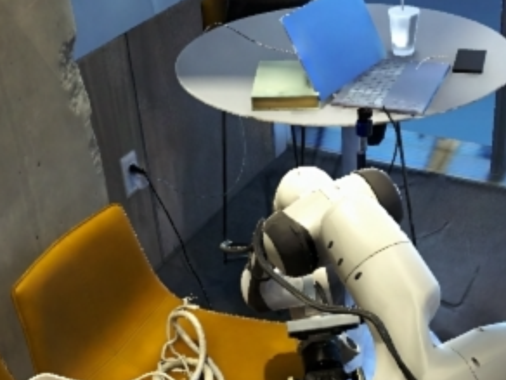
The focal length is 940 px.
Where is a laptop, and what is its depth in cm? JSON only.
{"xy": [326, 30], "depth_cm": 218.7}
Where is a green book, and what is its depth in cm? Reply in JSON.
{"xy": [271, 92], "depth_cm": 214.8}
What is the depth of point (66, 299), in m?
1.819
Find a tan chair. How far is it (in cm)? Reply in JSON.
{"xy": [85, 299], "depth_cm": 187.5}
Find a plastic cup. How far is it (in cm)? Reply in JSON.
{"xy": [402, 37], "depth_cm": 239.5}
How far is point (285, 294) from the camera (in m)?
1.749
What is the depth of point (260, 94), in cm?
214.1
